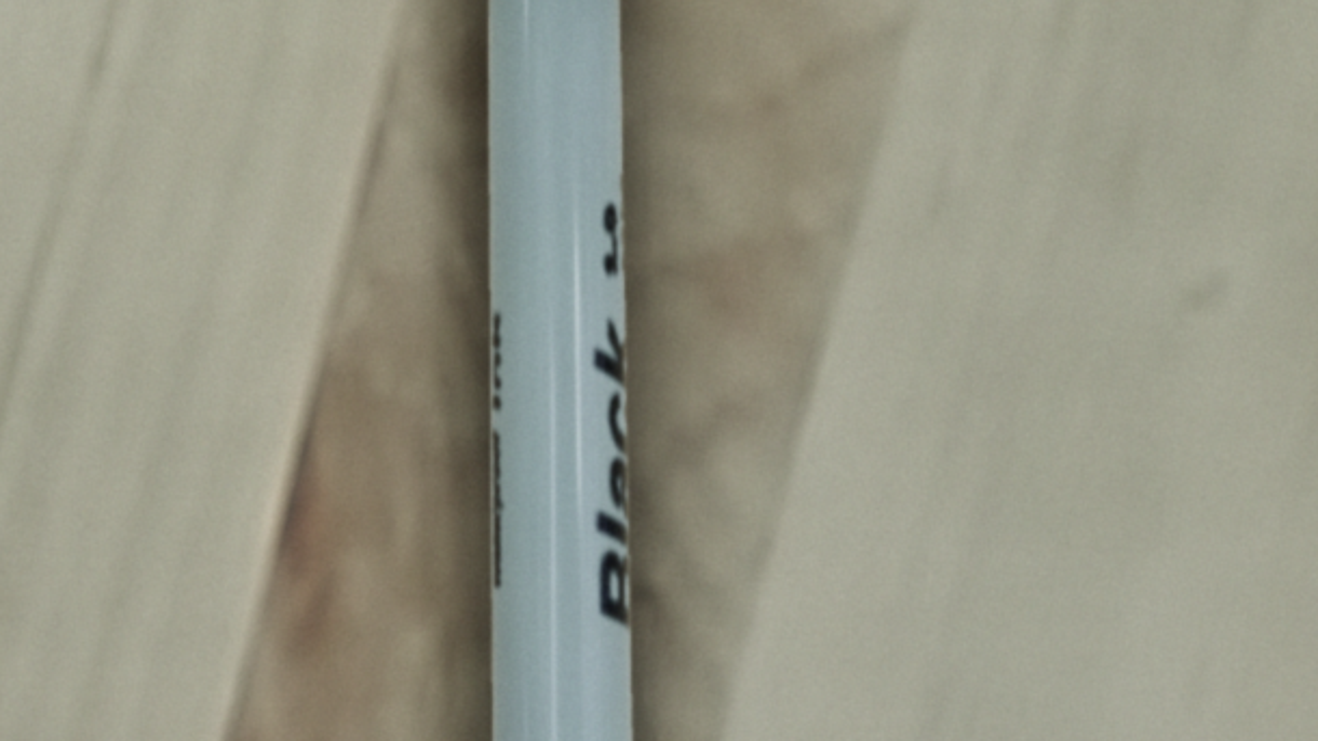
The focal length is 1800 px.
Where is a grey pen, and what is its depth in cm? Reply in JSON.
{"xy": [552, 212], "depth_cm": 14.4}
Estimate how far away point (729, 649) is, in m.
0.158
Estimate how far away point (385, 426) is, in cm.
15.6
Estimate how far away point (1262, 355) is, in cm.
15.6
